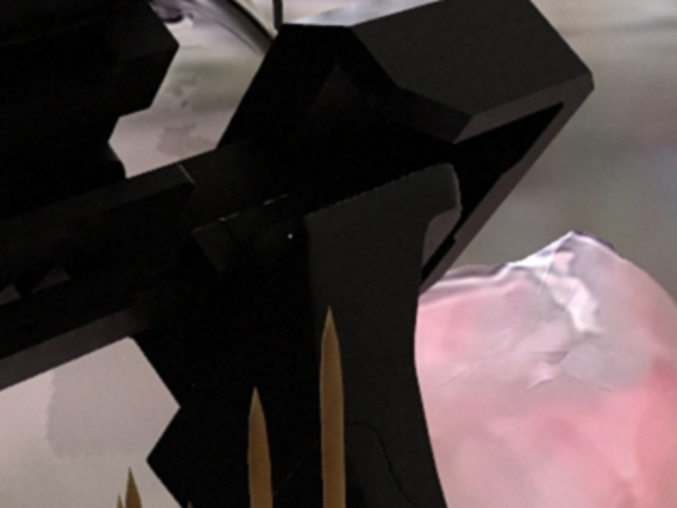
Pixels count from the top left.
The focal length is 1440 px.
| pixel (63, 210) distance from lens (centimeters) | 16.7 |
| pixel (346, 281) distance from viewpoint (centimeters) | 16.9 |
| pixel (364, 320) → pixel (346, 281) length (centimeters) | 0.6 |
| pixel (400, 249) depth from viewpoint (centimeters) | 17.5 |
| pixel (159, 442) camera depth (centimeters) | 20.3 |
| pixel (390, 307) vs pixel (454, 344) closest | pixel (390, 307) |
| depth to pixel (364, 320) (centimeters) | 17.2 |
